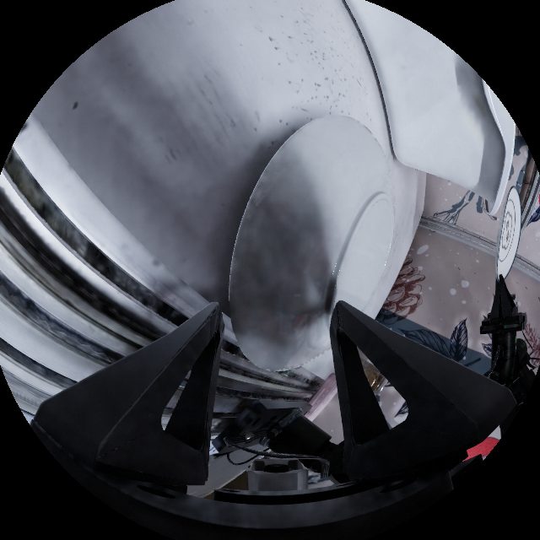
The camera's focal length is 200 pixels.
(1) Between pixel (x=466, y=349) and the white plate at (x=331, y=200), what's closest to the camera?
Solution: The white plate at (x=331, y=200).
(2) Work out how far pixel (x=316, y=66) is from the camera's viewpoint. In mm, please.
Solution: About 73 millimetres.
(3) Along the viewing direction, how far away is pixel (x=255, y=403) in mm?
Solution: About 142 millimetres.
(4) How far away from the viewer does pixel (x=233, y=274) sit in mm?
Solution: About 66 millimetres.
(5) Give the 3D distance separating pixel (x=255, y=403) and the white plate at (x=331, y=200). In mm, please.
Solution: About 163 millimetres.
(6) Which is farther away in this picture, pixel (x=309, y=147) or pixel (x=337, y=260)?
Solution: Pixel (x=337, y=260).
